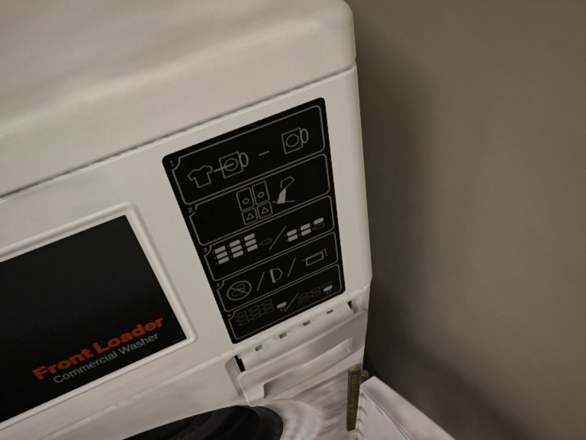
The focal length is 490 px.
Q1. Give the depth of the surface at (x=312, y=137) relative to the camera. In centimeters, please. Roughly is fine. Spell it out.
A1. Thirty-three centimetres

Q2. What's the camera depth reading for the surface at (x=552, y=283) (centimeters)? Roughly is fine. Spell it out.
A2. Forty-eight centimetres

Q3. need distance the surface at (x=491, y=10) to the surface at (x=382, y=206)
In centimeters, please. Roughly is fine. Spell it out.
A3. Thirty-nine centimetres

